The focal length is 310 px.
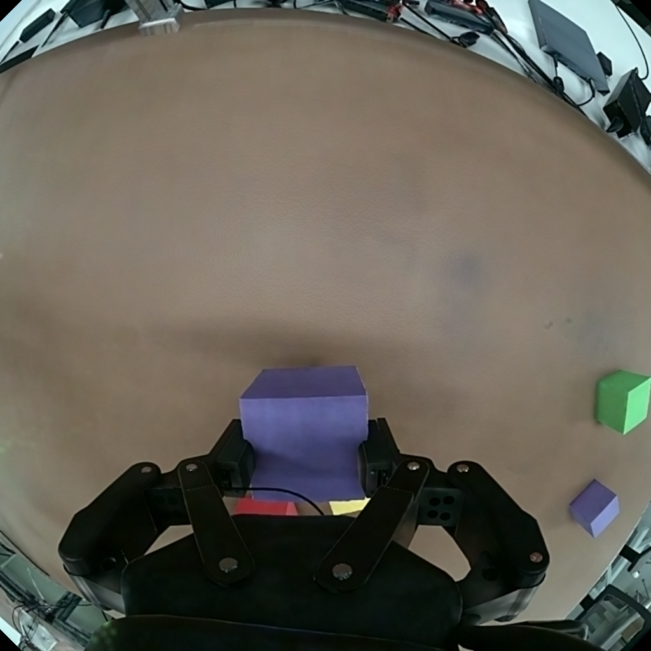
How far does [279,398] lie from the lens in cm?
13.4

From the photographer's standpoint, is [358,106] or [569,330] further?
[569,330]

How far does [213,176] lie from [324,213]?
0.393 feet

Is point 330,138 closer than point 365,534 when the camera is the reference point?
No

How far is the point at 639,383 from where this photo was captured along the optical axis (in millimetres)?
234

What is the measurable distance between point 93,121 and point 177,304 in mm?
294

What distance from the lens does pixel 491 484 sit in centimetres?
8.4

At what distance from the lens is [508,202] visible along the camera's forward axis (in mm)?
272

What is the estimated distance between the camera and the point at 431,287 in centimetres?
28.1

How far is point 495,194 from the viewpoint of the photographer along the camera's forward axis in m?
0.271

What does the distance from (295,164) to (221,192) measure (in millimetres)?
78

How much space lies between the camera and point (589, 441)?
301 millimetres

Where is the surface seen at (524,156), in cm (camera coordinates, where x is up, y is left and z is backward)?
(19.7, -23.2, -26.6)

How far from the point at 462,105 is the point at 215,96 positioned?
0.277 metres

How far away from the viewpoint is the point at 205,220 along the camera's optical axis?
0.273 metres

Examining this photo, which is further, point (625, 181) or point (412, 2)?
point (625, 181)

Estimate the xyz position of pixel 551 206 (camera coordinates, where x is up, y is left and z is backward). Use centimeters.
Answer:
(13.9, -26.4, -27.2)
